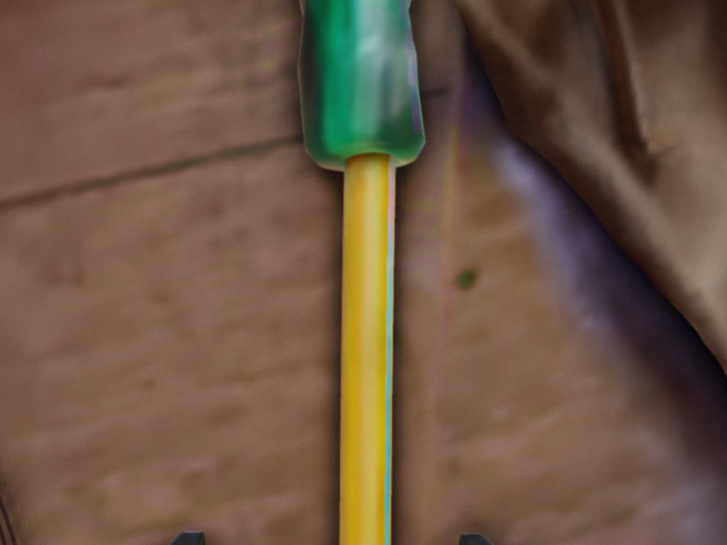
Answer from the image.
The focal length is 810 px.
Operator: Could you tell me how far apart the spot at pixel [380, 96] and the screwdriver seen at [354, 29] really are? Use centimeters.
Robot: My estimate is 1.0 centimeters.
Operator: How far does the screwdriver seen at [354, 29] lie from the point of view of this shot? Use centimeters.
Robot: 11.0 centimeters.
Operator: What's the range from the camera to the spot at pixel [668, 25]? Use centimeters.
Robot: 11.5 centimeters or so.
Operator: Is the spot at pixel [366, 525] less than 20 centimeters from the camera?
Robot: yes
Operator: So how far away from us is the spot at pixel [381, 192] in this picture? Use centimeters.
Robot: 11.1 centimeters.
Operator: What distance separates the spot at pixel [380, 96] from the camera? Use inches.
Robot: Its depth is about 4.3 inches.
